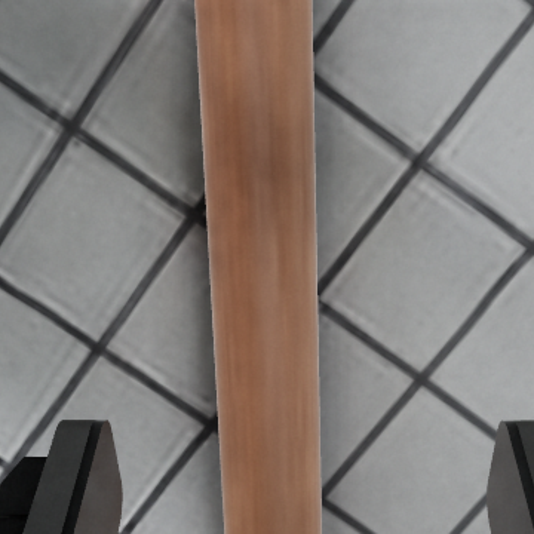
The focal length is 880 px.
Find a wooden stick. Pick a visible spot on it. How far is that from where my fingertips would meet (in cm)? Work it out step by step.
Where the fingertips would meet: at (305, 467), depth ≈ 13.8 cm
Wooden stick: at (266, 389), depth ≈ 21.7 cm
Ahead = object depth − fingertip depth = 21.7 − 13.8 = 7.9 cm
Right of the fingertips ≈ -1.0 cm
Down from the fingertips ≈ -0.1 cm
Distance = √(ahead² + right² + down²) = √(7.9² + (-1.0)² + (-0.1)²) = 8.0 cm
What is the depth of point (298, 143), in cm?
20.3
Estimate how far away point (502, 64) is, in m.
0.219
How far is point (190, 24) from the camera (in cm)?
21.8
